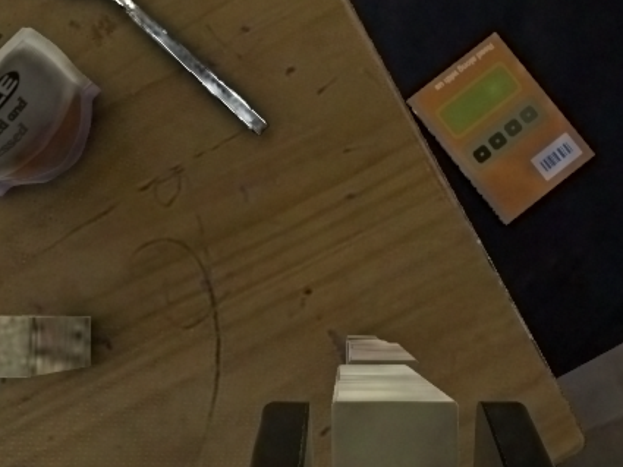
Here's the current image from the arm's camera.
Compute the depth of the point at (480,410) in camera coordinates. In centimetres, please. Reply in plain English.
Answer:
The estimated depth of the point at (480,410) from the camera is 10.7 cm.
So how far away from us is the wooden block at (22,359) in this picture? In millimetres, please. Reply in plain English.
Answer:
The camera is separated from the wooden block at (22,359) by 320 mm.
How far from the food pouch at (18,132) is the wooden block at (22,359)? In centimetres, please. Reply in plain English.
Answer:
The Euclidean distance from the wooden block at (22,359) to the food pouch at (18,132) measures 9.6 cm.
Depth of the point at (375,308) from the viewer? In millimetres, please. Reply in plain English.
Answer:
The camera is separated from the point at (375,308) by 390 mm.
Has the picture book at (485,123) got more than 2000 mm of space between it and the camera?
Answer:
nope
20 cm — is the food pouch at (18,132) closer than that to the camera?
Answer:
nope
